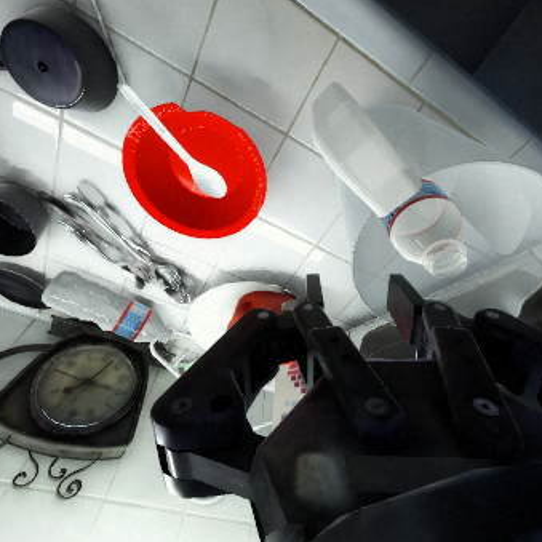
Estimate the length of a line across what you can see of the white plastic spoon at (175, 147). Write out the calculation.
Real span: about 14.7 cm
Edge pixels: (121, 93), (223, 195)
Span in the image = sqrt((223 - 121)^2 + (195 - 93)^2) = 144 px
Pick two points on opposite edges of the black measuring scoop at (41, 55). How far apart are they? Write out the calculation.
Real span: about 8.2 cm
Edge pixels: (25, 90), (65, 9)
Span in the image = sqrt((65 - 25)^2 + (90 - 9)^2) = 90 px
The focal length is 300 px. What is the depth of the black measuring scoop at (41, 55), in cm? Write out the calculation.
Depth = focal length * real span / span in the image = 300 * 8.2 / 90 = 27.3 cm
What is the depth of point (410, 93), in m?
0.311
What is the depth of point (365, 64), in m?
0.296
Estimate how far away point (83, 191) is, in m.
0.371
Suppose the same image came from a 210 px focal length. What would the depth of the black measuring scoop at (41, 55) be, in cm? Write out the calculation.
Depth = focal length * real span / span in the image = 210 * 8.2 / 90 = 19.1 cm
